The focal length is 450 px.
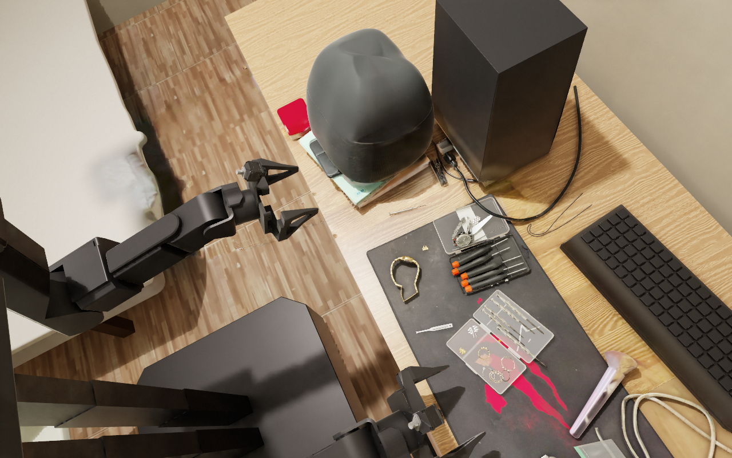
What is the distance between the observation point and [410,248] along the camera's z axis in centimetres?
84.4

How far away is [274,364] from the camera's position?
134.4cm

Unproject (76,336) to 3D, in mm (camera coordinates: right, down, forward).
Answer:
(-1142, 425, 1772)

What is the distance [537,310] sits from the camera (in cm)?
76.3

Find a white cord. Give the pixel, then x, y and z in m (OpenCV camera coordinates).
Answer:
[637,402], at (0.409, 0.261, 0.678)

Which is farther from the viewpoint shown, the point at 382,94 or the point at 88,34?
the point at 88,34

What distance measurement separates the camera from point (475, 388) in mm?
732

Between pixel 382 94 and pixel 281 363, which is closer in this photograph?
pixel 382 94

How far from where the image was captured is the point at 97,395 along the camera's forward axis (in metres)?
0.738

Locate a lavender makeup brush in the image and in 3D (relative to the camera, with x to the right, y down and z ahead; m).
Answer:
[592,407], at (0.342, 0.268, 0.677)

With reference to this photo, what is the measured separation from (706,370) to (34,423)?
3.340 ft

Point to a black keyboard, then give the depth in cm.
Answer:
(639,267), 75.1 cm

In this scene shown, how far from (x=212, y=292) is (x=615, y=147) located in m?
1.450

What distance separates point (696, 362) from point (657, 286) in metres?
0.123

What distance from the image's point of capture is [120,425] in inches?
33.91

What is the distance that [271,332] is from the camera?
4.544 ft

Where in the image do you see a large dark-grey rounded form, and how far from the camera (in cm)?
(366, 90), 71.2 cm

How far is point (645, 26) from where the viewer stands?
2.454ft

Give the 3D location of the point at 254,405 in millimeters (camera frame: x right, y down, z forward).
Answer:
(-324, 512, 1309)

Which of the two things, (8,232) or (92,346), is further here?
(92,346)

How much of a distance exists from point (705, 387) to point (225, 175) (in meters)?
1.764

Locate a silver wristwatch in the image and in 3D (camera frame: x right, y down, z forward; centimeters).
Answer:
[463,241], at (17.7, 2.3, 81.6)
